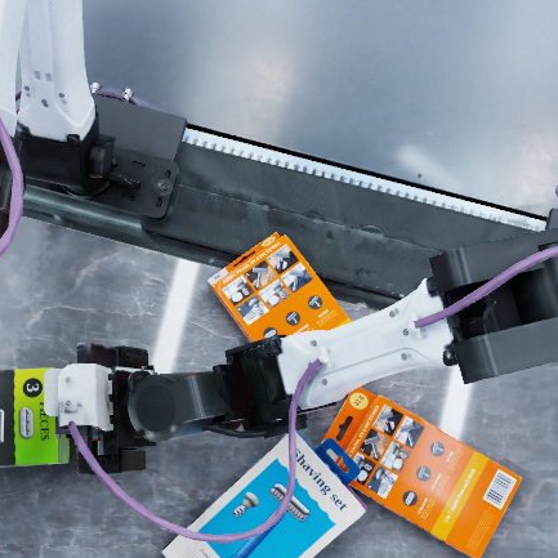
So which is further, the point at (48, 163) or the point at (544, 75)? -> That's the point at (544, 75).
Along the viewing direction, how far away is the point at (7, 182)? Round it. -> 58 cm, roughly.
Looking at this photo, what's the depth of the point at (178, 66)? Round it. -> About 99 cm from the camera.
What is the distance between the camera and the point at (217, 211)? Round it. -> Close to 96 cm.
